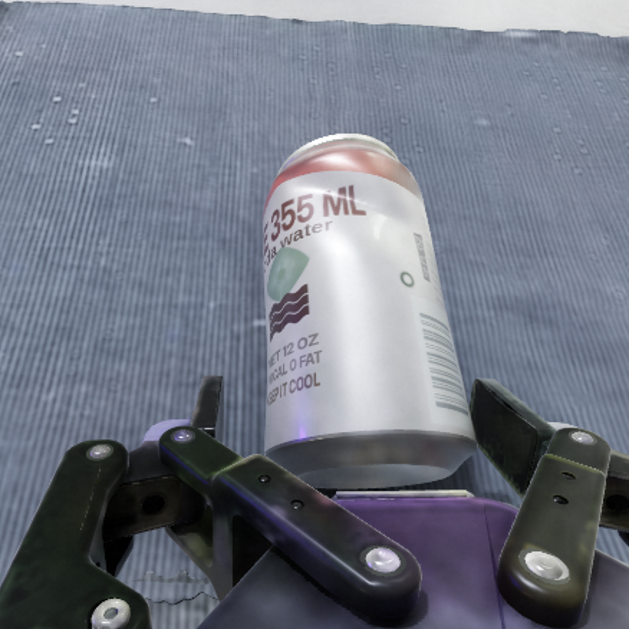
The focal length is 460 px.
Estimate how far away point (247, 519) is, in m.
0.085
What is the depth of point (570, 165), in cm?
26.0
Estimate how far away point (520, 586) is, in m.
0.068
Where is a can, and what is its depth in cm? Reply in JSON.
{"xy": [408, 422], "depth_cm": 11.8}
